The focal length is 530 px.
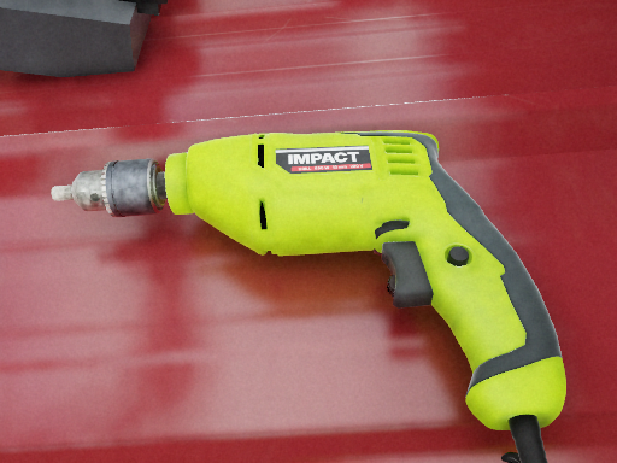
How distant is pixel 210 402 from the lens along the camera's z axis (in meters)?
0.305

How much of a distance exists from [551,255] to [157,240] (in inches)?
10.78

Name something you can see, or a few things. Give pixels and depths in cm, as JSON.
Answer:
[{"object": "black power cord", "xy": [530, 446], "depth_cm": 23.5}]

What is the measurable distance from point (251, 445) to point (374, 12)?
450 mm

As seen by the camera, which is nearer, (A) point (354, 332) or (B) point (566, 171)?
(A) point (354, 332)

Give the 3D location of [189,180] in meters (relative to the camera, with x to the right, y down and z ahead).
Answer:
(-0.077, -0.033, 0.341)

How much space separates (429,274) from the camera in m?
0.297

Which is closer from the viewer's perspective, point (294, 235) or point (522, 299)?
point (522, 299)

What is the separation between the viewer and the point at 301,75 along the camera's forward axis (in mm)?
488

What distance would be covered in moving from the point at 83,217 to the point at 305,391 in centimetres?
22.2

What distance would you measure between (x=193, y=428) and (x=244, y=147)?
17.2 centimetres

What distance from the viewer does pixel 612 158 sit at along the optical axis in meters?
0.397

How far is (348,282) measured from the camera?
34.9cm

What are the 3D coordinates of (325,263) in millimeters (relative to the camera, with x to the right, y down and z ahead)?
(12, 22, 360)

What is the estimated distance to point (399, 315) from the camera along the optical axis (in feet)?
1.082

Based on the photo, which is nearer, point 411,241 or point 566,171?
point 411,241

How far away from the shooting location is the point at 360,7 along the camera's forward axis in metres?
0.561

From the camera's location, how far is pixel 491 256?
0.965 ft
